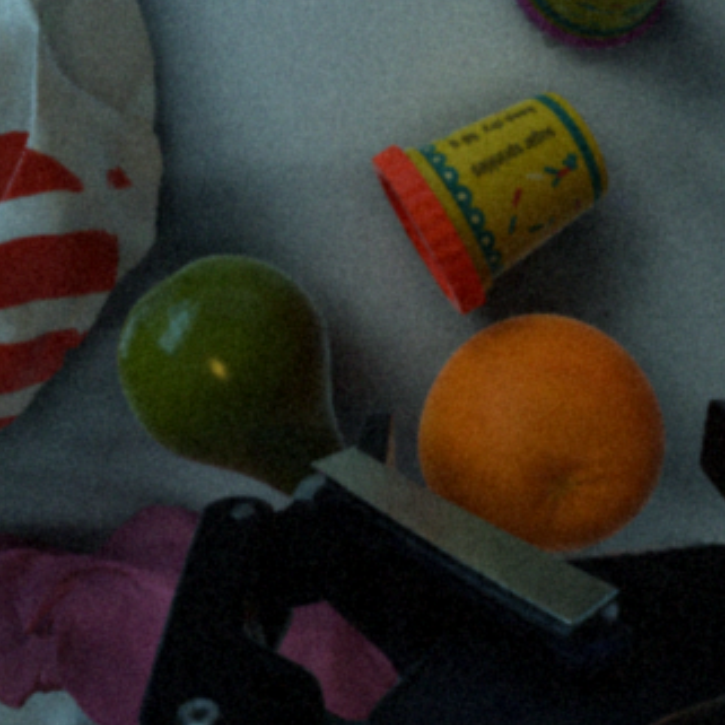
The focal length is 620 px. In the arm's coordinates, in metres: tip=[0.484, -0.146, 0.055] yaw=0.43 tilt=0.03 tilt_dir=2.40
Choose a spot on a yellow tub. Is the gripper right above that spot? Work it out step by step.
Yellow tub: at (545, 166)
Going straight down, the gripper lands at: (527, 370)
Gap right in the picture ≈ -0.002 m
Gap up in the picture ≈ 0.070 m
Picture right, in the arm's axes = (cos(yaw), sin(yaw)) = (cos(0.43), sin(0.43)) = (0.909, 0.417)
Picture up, in the arm's axes = (-sin(yaw), cos(yaw)) = (-0.417, 0.909)
Move = gap right · picture right + gap up · picture up = -0.002 · (0.909, 0.417) + 0.070 · (-0.417, 0.909) = (-0.031, 0.063) m
Goal = tip + move = (0.484, -0.146) + (-0.031, 0.063) = (0.453, -0.083) m
Length of the move = √((-0.031)² + 0.063²) = 0.070 m
Lined up (within 0.02 m)? 0.070 ≥ 0.02, so no
